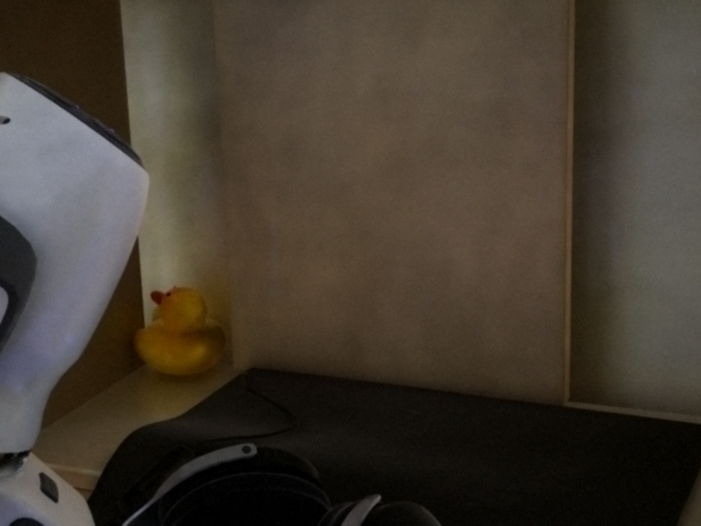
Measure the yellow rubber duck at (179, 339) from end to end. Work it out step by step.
True size ≈ 7.9 cm
Edge pixels: (166, 373), (199, 292)
Size in pixels = sqrt((199 - 166)^2 + (373 - 292)^2) = 87 px
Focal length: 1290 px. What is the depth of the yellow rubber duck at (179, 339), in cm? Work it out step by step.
Depth = focal length * true size / size in pixels = 1290 * 7.9 / 87 = 117.1 cm
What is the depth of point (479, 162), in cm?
102.2
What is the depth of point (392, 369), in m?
1.102
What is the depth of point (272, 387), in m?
1.112
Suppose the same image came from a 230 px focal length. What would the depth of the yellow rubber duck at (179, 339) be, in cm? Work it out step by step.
Depth = focal length * true size / size in pixels = 230 * 7.9 / 87 = 20.9 cm
